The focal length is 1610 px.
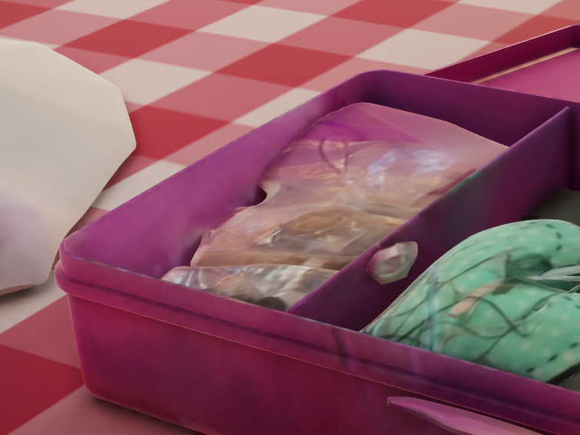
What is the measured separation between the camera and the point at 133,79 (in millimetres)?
710

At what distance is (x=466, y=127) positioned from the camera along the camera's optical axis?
0.552 m

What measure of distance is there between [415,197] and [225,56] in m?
0.270

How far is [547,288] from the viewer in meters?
0.399

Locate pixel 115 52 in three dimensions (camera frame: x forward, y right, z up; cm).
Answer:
(74.6, -8.1, 7.7)

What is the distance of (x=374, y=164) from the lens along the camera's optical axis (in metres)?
0.506

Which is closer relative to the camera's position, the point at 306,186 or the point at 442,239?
the point at 442,239

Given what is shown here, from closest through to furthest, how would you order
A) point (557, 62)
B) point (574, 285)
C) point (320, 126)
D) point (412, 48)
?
point (574, 285) < point (320, 126) < point (557, 62) < point (412, 48)

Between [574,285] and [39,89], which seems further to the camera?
[39,89]

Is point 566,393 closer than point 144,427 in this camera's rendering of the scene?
Yes

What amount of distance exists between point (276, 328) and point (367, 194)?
9.4cm

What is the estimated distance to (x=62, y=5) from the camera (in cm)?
81.9

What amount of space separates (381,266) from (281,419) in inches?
1.94

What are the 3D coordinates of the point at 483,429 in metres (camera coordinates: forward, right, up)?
(0.355, 0.043, -0.047)

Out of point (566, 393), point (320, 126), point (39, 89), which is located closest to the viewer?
point (566, 393)

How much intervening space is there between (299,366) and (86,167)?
8.39 inches

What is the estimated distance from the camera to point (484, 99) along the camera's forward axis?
0.544m

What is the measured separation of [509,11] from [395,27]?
0.058 m

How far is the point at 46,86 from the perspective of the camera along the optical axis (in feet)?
2.115

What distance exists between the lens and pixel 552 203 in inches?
20.35

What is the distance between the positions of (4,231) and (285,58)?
9.26 inches

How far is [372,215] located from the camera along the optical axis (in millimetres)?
469

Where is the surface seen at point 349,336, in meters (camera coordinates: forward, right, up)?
(0.389, 0.014, -0.029)
